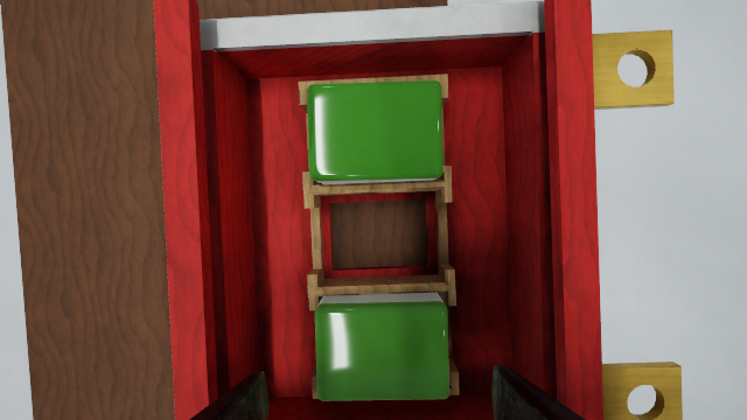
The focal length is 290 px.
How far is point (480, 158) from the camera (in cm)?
13.7
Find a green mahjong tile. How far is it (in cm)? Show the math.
Location: (405, 364)
Endpoints: (316, 347), (447, 346)
Size in the image = sqrt((447 - 316)^2 + (347 - 346)^2) = 131 px
Real size ≈ 5.1 cm
Distance from the camera = focal length * real size / size in the image = 290 * 5.1 / 131 = 11.3 cm
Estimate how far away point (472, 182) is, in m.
0.14
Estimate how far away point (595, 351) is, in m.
0.10
